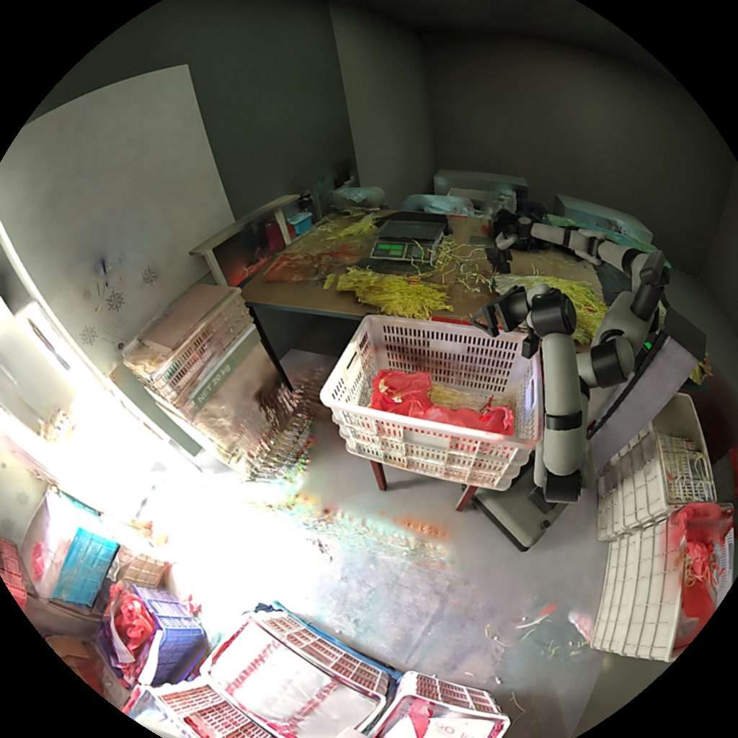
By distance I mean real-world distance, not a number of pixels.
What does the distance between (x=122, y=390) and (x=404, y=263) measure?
1.61 m

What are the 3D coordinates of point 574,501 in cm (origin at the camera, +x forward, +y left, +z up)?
(37.2, -34.9, -22.5)

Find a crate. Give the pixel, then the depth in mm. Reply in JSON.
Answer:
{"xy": [618, 556], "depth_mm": 865}

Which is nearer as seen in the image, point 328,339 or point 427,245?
point 427,245

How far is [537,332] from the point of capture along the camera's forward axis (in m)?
0.39

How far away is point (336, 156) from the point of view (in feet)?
6.19

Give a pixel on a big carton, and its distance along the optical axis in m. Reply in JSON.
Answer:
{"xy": [249, 389], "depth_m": 1.438}

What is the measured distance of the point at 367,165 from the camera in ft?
7.38

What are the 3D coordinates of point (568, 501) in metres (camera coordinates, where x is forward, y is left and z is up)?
(0.379, -0.339, -0.225)

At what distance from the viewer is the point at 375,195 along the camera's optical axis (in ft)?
5.97

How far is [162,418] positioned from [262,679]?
4.803ft

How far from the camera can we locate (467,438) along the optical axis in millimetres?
684

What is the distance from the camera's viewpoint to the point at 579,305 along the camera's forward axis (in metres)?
0.98

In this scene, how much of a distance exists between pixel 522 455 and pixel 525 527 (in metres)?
0.66

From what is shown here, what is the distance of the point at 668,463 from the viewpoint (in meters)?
0.71

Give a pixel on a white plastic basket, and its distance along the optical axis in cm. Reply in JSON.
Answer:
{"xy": [517, 393], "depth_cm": 102.5}

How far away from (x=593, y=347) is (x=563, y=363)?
23.1 cm

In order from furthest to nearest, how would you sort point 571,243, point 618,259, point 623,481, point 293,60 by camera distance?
1. point 293,60
2. point 623,481
3. point 571,243
4. point 618,259

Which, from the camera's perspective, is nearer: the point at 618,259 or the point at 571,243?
the point at 618,259

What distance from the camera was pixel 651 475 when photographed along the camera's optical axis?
77.1cm
